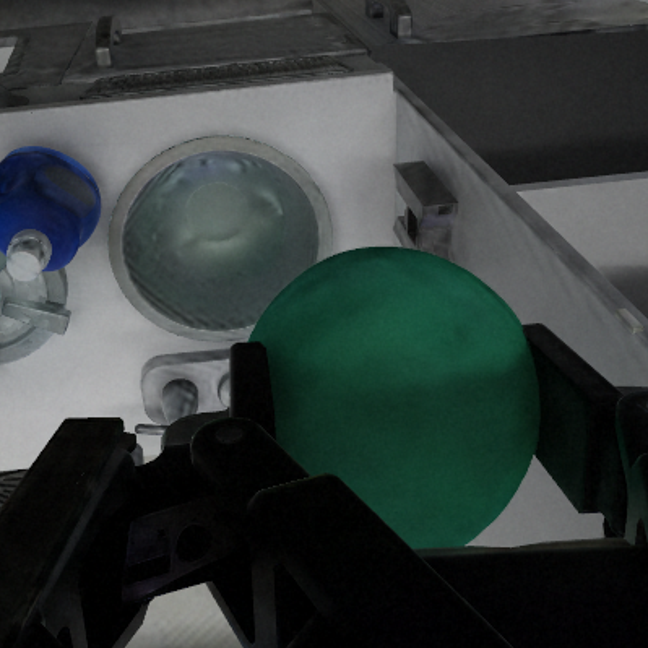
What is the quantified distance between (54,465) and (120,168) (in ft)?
1.487

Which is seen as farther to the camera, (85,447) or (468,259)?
(468,259)

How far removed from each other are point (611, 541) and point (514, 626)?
0.022 metres

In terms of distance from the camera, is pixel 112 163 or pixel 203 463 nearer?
pixel 203 463

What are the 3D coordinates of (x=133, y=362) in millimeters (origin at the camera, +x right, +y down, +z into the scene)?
(-151, 31, 608)

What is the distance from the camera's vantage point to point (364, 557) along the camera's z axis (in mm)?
89

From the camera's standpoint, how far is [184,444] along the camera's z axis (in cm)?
12.9

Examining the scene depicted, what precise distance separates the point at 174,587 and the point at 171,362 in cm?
49.0

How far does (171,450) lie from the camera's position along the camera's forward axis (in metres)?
0.127

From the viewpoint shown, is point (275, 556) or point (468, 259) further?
point (468, 259)

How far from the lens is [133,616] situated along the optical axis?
0.380 feet

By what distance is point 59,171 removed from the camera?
0.480 m

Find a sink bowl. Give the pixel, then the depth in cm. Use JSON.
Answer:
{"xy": [202, 216], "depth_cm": 62.0}

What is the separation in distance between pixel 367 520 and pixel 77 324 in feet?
1.726

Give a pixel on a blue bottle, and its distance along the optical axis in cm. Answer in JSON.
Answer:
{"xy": [51, 195], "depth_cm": 45.0}

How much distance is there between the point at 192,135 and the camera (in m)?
0.524

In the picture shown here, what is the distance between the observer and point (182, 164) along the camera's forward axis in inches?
22.62

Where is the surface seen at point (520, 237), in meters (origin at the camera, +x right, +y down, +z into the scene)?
(0.083, -0.038, 0.351)

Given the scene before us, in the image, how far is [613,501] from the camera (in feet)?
0.443
